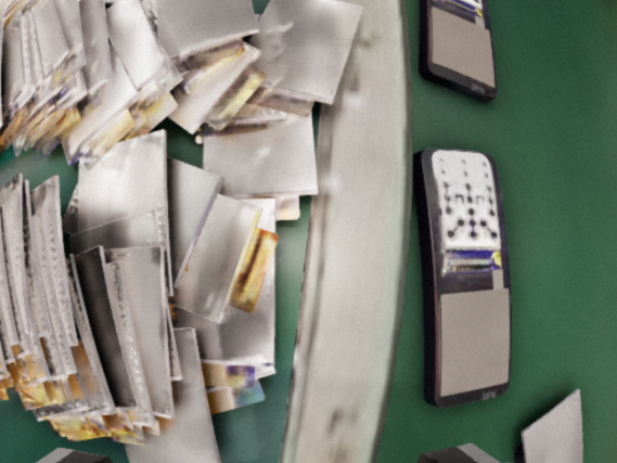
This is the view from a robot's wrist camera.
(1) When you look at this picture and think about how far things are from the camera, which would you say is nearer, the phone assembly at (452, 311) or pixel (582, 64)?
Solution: The phone assembly at (452, 311).
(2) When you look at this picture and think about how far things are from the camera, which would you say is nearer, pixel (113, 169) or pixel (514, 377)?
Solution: Pixel (113, 169).
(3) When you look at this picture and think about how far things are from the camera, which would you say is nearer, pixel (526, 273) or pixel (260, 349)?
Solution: Pixel (260, 349).
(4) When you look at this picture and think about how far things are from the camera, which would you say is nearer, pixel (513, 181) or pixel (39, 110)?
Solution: Pixel (39, 110).
